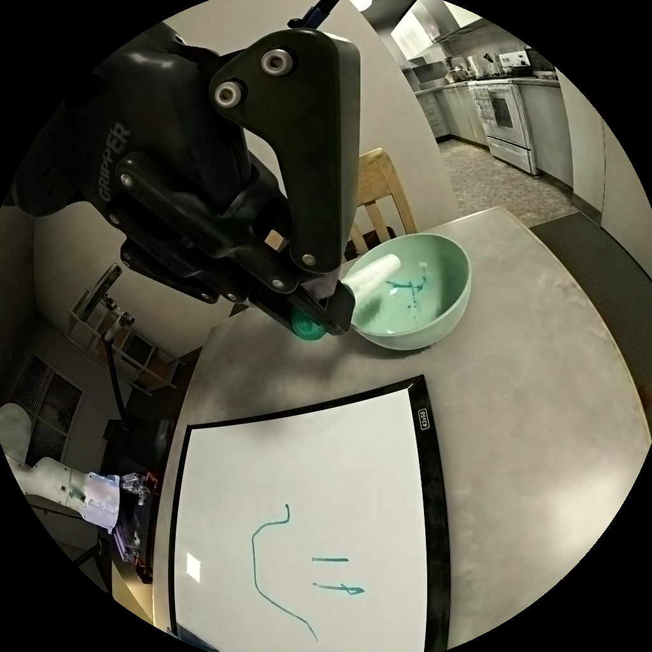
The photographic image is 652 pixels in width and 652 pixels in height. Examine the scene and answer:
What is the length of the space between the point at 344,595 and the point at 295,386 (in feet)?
0.894

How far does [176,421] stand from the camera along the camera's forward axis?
0.502 m

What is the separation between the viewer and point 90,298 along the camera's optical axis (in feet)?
1.220

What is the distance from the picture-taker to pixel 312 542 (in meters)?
0.166

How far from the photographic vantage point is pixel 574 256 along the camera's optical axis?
2.547ft

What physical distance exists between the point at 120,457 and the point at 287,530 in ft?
2.899

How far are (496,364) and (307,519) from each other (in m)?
0.249

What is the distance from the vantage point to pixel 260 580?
150mm

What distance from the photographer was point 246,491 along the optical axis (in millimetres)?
241

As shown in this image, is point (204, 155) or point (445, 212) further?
point (445, 212)

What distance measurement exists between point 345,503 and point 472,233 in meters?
0.405

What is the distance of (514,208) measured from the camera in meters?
1.212

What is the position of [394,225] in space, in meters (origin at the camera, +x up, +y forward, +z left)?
(0.559, 1.214, -0.382)

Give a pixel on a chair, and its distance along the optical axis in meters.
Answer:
(370, 172), 0.414 meters

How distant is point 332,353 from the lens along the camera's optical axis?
1.081 ft

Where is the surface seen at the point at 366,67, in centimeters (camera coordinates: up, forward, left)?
(111.0, 57.9, -17.4)

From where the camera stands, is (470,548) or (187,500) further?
(187,500)

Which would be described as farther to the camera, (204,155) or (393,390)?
(393,390)
